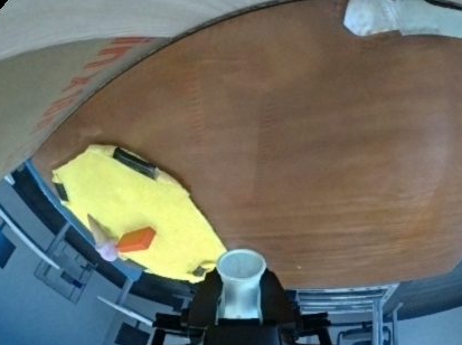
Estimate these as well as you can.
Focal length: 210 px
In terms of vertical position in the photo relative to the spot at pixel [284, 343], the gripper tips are further up.
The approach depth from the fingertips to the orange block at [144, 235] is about 9.8 centimeters.
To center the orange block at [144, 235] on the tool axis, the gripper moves 11.9 centimeters to the left and 3.2 centimeters down.
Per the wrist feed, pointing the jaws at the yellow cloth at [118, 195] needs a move up.
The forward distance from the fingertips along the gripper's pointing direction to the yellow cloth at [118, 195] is 9.8 centimeters.
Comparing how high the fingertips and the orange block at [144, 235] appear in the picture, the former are lower.
